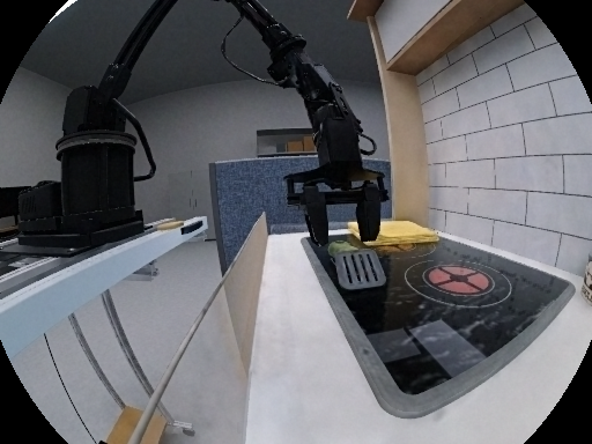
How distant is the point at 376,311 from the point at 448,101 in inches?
12.83

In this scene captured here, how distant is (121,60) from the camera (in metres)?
0.14

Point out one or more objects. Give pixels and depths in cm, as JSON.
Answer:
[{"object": "yellow folded cloth", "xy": [391, 231], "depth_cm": 26.1}]

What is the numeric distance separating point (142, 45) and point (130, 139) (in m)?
0.12

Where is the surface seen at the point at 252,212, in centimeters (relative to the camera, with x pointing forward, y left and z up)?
(52.3, 10.5, 2.4)

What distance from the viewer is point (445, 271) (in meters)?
0.15

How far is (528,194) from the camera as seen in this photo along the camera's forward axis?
0.451 feet

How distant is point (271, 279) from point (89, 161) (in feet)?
0.65

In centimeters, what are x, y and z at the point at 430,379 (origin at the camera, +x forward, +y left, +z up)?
(5.5, -5.0, -5.8)

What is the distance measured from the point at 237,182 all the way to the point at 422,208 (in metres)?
0.40

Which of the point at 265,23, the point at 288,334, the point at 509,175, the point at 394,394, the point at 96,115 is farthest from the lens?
the point at 265,23

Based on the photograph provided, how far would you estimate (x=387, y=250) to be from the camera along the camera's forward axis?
0.22 m

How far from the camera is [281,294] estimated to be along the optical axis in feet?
0.49

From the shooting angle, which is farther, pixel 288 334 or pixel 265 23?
pixel 265 23

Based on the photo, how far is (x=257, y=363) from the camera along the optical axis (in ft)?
0.27

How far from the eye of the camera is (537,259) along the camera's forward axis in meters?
0.13

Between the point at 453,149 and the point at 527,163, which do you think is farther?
the point at 453,149

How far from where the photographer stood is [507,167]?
0.16 metres
